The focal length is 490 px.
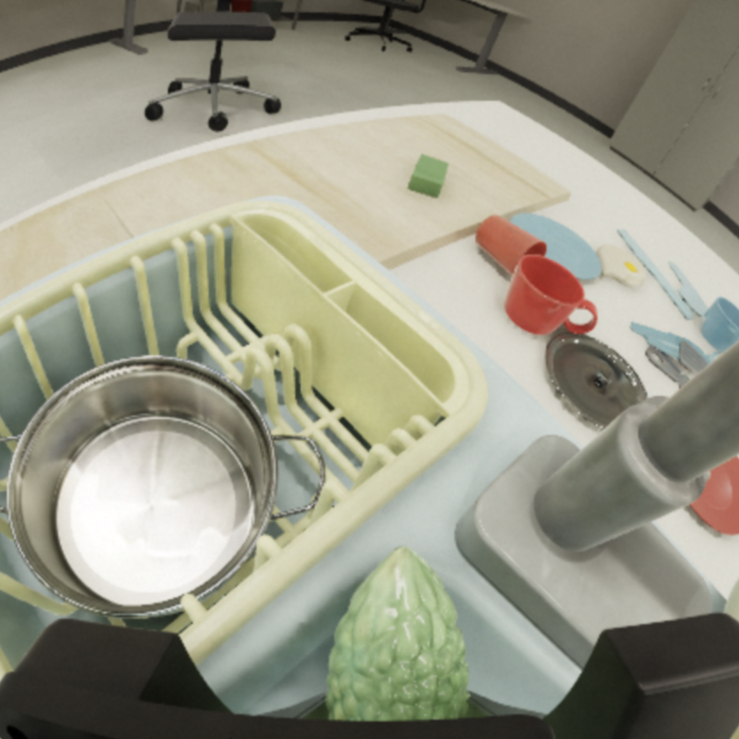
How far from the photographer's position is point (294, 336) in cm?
18.5

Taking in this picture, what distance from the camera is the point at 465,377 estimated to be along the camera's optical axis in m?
0.17

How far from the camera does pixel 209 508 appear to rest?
0.18 m

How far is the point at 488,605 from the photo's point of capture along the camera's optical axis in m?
0.12

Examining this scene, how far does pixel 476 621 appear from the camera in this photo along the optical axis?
0.417 feet

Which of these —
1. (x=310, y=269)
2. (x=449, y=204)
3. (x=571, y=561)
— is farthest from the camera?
(x=449, y=204)

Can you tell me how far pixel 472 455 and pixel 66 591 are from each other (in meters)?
0.14

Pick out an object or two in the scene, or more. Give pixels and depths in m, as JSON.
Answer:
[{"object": "red mug", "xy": [547, 308], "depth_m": 0.335}, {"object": "pot lid", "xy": [598, 382], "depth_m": 0.339}, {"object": "grey faucet", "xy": [582, 506], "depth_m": 0.105}, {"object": "red cup", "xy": [511, 243], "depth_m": 0.386}, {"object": "yellow dish rack", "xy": [308, 303], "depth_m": 0.186}]

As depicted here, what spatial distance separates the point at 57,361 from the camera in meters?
0.17

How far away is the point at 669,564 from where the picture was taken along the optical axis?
123 millimetres

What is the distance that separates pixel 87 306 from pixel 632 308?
1.502 feet

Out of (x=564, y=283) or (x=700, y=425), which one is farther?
(x=564, y=283)

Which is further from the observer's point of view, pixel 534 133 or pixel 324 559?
pixel 534 133

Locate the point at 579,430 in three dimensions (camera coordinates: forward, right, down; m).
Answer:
(0.310, 0.143, 0.039)

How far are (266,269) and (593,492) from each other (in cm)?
15.2

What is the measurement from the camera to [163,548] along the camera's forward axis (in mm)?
162

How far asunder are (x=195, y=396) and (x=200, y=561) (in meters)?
0.07

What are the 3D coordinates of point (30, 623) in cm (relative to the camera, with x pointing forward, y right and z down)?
(12.3, -12.0, 7.9)
